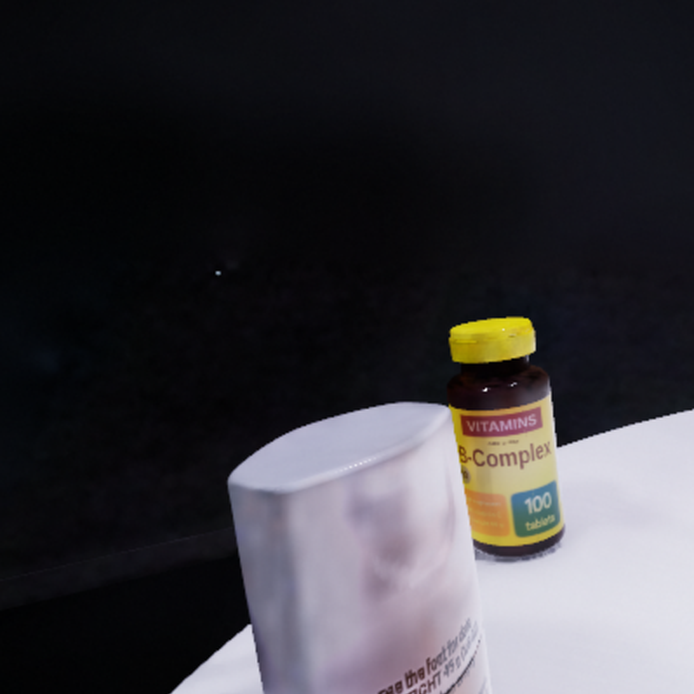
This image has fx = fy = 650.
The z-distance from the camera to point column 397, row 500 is 0.11 m.
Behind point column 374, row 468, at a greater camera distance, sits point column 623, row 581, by 0.16 m.
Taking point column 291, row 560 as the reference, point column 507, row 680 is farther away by 0.12 m.
